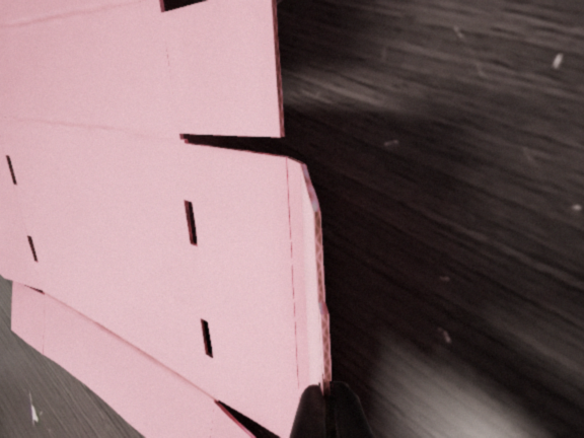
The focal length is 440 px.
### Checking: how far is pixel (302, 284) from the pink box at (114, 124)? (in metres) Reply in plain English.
Straight-line distance, pixel (302, 284) to the pink box at (114, 124): 0.092 meters.

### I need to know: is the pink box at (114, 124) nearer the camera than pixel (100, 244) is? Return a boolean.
true

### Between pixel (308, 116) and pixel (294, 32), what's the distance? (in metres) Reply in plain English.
Pixel (308, 116) and pixel (294, 32) sit about 0.027 meters from each other.

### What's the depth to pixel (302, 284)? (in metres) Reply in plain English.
From the viewpoint of this photo, pixel (302, 284) is 0.121 meters away.

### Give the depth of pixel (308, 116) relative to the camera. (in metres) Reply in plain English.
The z-distance from the camera to pixel (308, 116) is 0.138 meters.

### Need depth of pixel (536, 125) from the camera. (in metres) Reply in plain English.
From the viewpoint of this photo, pixel (536, 125) is 0.098 meters away.

